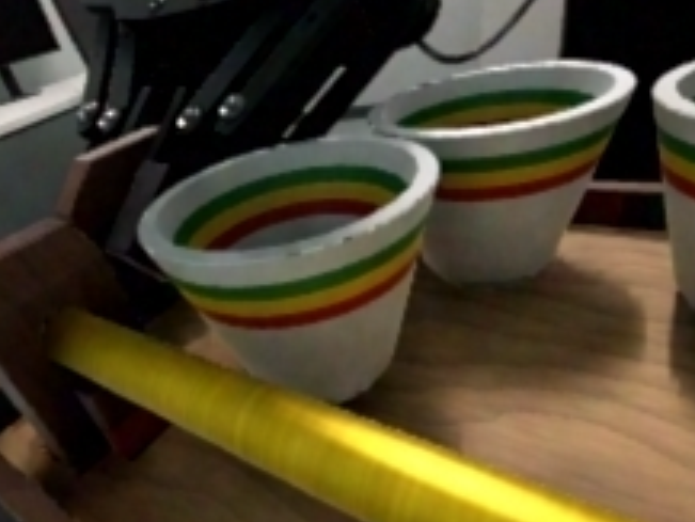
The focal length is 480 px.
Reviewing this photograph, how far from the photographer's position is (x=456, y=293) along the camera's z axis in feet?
0.30

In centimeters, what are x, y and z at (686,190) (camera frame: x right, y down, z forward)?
(4.2, -0.7, 6.8)

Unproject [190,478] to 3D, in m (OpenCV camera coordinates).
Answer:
(-0.023, 0.032, 0.062)

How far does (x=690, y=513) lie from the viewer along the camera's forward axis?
0.170 feet

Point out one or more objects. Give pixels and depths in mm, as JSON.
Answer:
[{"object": "cup", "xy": [267, 235], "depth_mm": 81}, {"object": "brown wooden structure", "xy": [8, 299], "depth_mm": 55}]

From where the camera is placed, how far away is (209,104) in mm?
92

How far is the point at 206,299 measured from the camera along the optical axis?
0.177 ft

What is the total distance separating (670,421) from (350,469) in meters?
0.05

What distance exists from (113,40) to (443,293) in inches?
4.12

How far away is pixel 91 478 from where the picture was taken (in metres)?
0.06

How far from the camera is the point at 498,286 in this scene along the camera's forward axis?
0.09 meters

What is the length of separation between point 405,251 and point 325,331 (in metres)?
0.01

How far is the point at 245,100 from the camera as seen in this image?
0.09 m

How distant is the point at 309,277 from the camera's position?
5.0 centimetres
